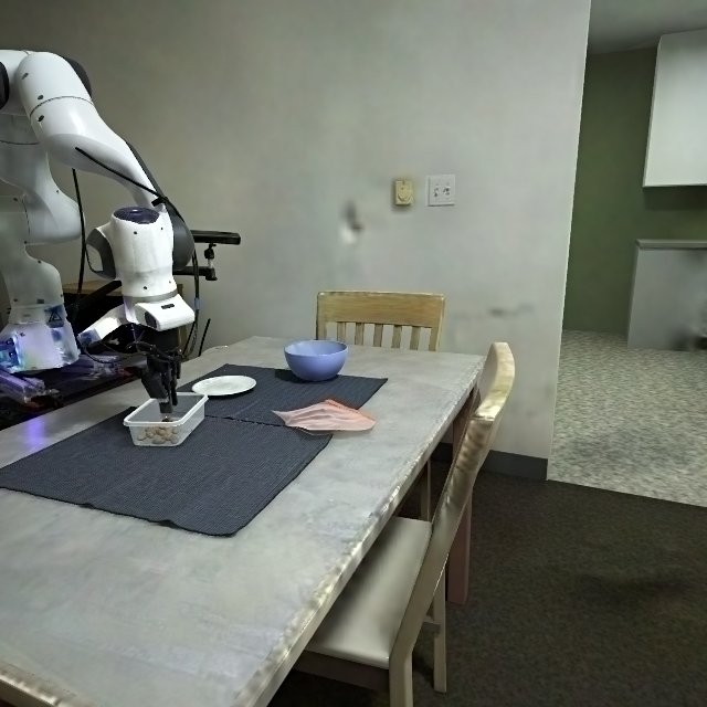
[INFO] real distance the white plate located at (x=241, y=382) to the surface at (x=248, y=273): 1.57 m
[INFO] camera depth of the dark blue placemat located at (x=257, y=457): 0.84 m
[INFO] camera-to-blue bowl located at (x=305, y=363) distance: 1.18 m
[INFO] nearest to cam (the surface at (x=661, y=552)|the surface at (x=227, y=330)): The surface at (x=661, y=552)
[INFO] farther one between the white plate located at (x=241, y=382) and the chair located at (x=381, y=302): The chair
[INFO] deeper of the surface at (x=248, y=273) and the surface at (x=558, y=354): The surface at (x=248, y=273)
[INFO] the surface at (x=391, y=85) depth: 2.17 m
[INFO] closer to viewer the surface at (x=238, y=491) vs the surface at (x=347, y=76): The surface at (x=238, y=491)
